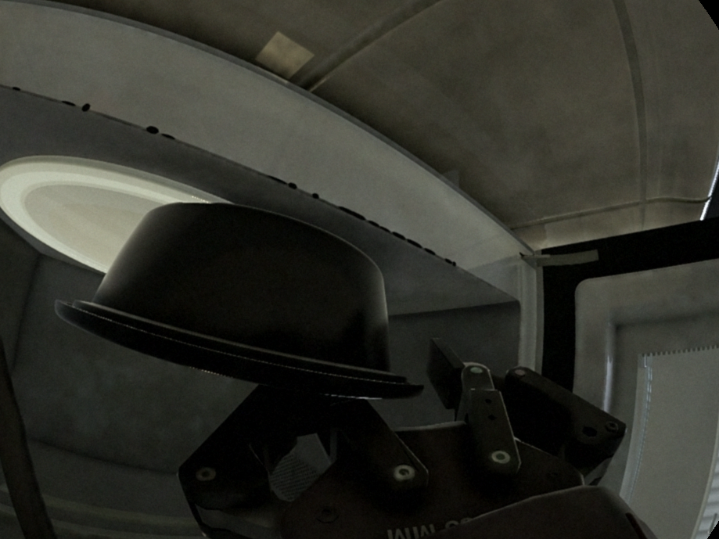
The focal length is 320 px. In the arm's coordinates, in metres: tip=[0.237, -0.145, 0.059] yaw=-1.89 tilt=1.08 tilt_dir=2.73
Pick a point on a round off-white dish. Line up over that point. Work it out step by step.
Round off-white dish: pixel (98, 235)
Going straight down, the gripper lands at: (392, 288)
Error right in the picture ≈ -0.193 m
Error up in the picture ≈ 0.011 m
Picture right, in the arm's axes = (cos(yaw), sin(yaw)) = (cos(-1.89), sin(-1.89)) = (-0.314, -0.949)
Picture up, in the arm's axes = (-sin(yaw), cos(yaw)) = (0.949, -0.314)
Move = error right · picture right + error up · picture up = -0.193 · (-0.314, -0.949) + 0.011 · (0.949, -0.314) = (0.071, 0.180) m
New position = tip + move = (0.237, -0.145) + (0.071, 0.180) = (0.308, 0.035) m
Length of the move = √(0.071² + 0.180²) = 0.193 m
Lined up to begin with (within 0.02 m)? 0.193 ≥ 0.02, so no
